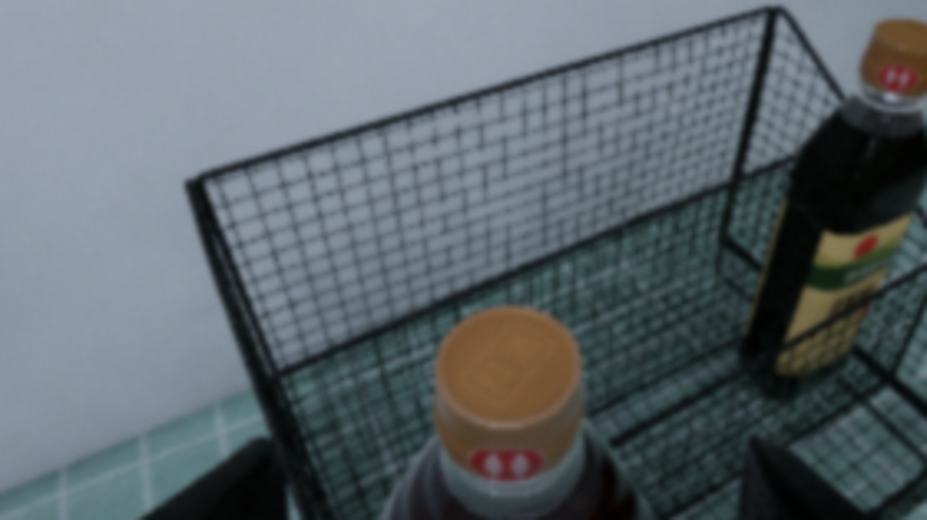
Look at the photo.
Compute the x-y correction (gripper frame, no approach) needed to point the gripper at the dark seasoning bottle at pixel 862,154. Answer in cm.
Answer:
You'd move 15.6 cm to the right and 2.2 cm up.
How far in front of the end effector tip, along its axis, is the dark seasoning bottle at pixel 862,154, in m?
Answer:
0.210 m.
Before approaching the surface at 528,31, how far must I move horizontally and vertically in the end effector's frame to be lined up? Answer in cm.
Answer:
Aligning the claw with the surface at 528,31 in gripper coordinates takes 0.4 cm to the left and 7.6 cm up.
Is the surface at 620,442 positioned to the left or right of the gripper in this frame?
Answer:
Right, as far as I can tell.
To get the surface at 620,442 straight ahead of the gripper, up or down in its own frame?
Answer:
In the gripper's frame, the vertical direction toward the surface at 620,442 is down.
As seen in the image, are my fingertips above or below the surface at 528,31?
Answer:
The fingertips appear below the surface at 528,31 in the image.
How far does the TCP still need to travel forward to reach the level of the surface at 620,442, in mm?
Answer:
About 153 mm.
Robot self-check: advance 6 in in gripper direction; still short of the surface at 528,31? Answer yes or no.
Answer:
yes
